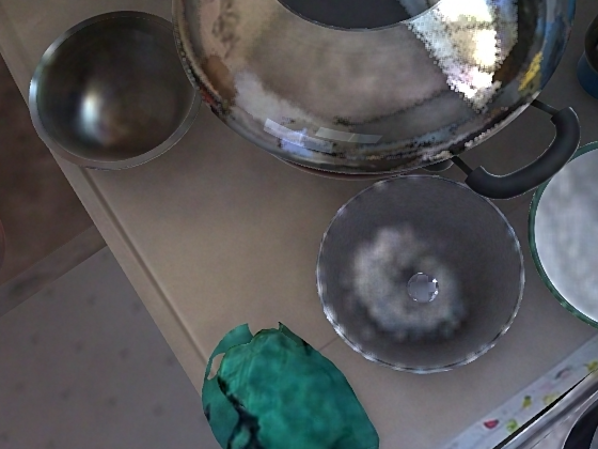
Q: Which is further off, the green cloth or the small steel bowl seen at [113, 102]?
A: That would be the small steel bowl.
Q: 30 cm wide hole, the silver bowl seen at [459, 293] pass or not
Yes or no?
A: Yes.
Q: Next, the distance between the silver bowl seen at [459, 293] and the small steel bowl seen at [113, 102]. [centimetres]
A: It comes to 42.8 cm.
